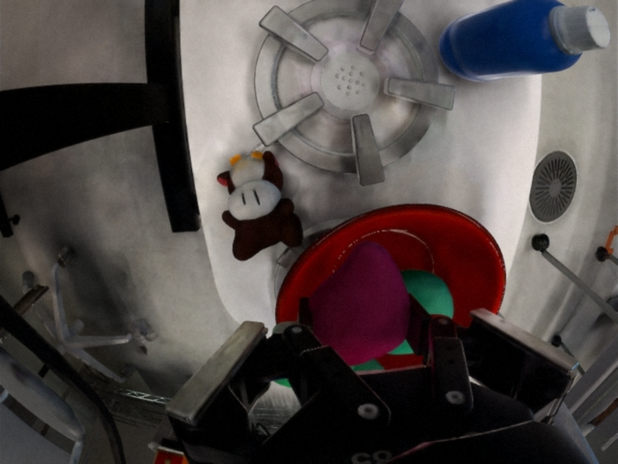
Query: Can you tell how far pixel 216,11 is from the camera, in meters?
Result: 0.159 meters.
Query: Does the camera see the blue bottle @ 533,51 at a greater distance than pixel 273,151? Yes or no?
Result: No.
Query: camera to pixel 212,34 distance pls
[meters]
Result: 0.167 meters.
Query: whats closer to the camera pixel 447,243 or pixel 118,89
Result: Pixel 447,243.
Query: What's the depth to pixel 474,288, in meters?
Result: 0.188 meters.
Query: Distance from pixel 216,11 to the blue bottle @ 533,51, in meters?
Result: 0.203 meters.
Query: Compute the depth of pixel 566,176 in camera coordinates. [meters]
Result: 0.612 meters.
